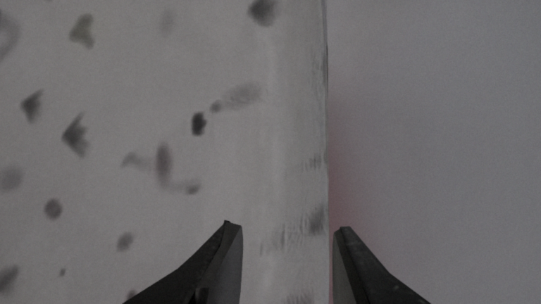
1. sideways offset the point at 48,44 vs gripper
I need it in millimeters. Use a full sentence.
The lateral shift required before the jaws line up with the point at 48,44 is 139 mm left.
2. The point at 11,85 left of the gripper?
yes
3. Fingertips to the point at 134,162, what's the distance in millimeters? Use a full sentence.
The point at 134,162 sits 147 mm from the gripper's fingertips.
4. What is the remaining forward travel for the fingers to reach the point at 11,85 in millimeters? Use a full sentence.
The approach-axis offset between the TCP and the point at 11,85 is 140 mm.
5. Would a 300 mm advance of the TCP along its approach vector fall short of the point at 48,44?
no
